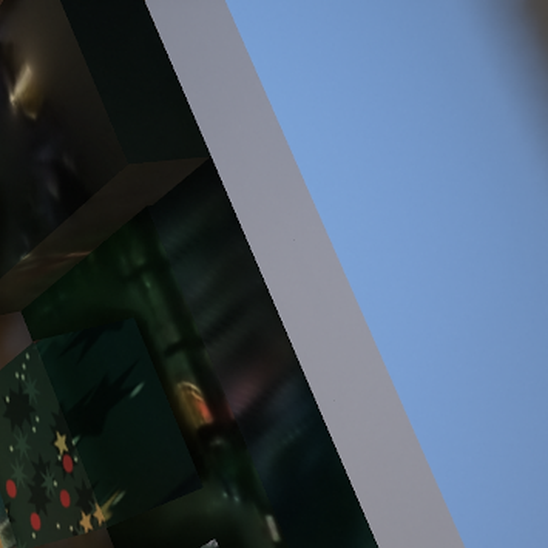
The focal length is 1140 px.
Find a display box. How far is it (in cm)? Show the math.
Location: (48, 420)
Opposite edges: (16, 356), (87, 532)
Apparent size = sqrt((87 - 16)**2 + (532 - 356)**2) = 190 px
Physical size ~ 10.5 cm
Distance = focal length * physical size / apparent size = 1140 * 10.5 / 190 = 63.0 cm
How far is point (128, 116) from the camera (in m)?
0.61
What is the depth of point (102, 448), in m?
0.63
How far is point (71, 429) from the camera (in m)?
0.62
